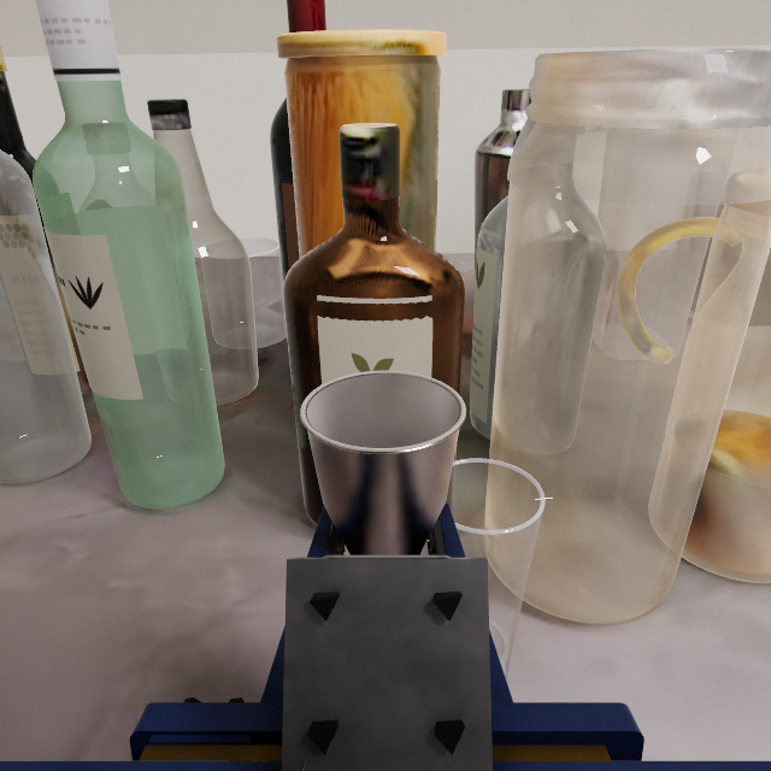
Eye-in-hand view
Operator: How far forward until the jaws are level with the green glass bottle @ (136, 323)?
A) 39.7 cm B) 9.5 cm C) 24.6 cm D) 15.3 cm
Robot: D
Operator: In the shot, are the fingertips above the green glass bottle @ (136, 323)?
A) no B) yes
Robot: A
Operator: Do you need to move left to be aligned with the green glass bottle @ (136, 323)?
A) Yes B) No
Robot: A
